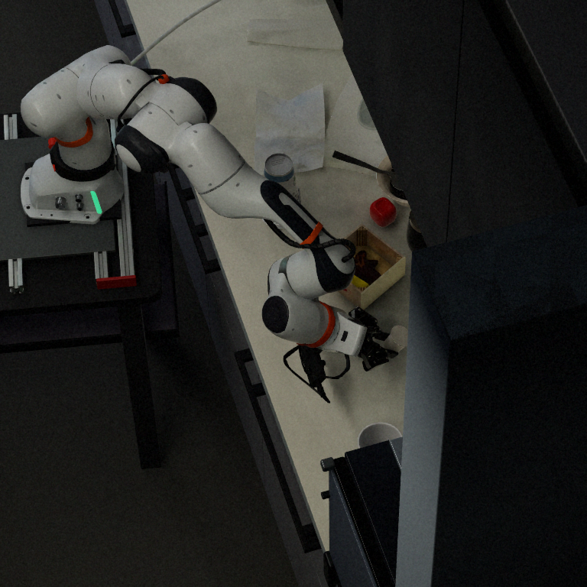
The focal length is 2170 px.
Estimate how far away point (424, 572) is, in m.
3.12
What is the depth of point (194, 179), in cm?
413.5
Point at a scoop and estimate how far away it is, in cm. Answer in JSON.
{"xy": [356, 162], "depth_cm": 467.2}
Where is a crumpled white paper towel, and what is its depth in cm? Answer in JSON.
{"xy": [291, 128], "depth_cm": 481.7}
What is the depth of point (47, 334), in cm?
488.0
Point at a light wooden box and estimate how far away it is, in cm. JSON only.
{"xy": [395, 270], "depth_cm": 454.0}
